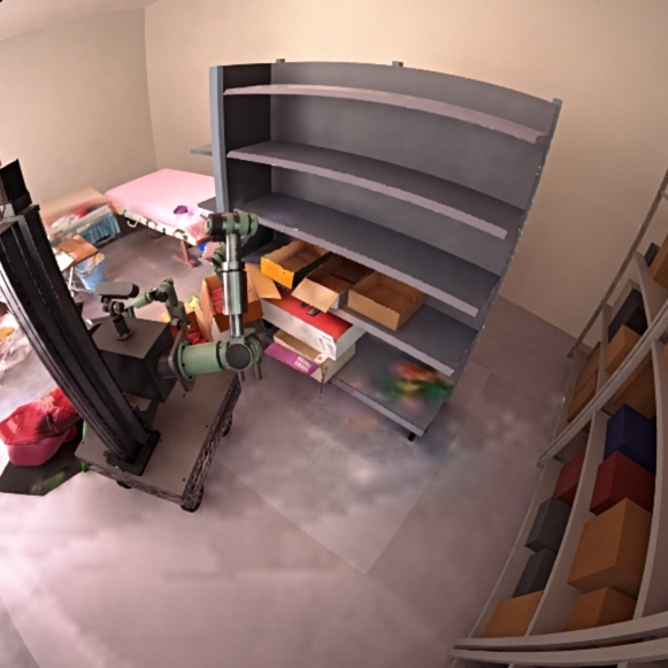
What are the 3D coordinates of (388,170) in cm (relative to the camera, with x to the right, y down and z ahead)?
(19.0, -59.9, 118.2)

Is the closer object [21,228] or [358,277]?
[21,228]

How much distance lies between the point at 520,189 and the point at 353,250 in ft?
2.118

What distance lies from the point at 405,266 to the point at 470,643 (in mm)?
1373

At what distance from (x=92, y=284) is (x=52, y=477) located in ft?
5.216

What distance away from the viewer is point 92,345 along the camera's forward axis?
79.1cm

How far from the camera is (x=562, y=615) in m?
0.598

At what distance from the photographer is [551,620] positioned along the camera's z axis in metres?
0.594

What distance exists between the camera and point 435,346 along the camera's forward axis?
1.345 m

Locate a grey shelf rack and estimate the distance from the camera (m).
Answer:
(335, 147), 1.391 m

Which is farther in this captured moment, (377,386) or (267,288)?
(377,386)

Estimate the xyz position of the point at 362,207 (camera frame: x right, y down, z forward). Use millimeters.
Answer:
(122, -560, 1484)

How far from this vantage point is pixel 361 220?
4.924ft

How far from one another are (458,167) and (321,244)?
59.4 centimetres

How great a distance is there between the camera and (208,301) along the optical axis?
1.479 metres

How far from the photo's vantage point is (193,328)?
6.316 ft

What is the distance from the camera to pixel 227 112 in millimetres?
1288

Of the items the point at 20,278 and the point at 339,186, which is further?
the point at 339,186

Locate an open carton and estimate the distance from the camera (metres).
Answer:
(338, 281), 1.634 metres
